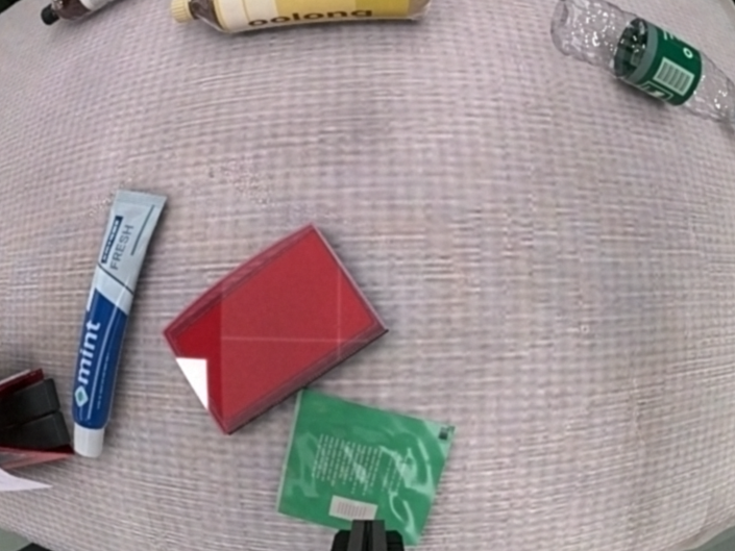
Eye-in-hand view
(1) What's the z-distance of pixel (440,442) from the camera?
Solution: 221 millimetres
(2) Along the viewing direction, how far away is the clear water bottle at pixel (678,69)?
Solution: 200 millimetres
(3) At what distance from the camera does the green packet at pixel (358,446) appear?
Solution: 220 millimetres
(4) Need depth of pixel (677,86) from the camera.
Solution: 211 millimetres
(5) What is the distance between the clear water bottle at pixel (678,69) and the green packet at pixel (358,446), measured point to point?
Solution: 362 millimetres
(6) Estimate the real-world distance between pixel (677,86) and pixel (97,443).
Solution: 513 millimetres
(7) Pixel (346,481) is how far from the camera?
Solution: 217 millimetres
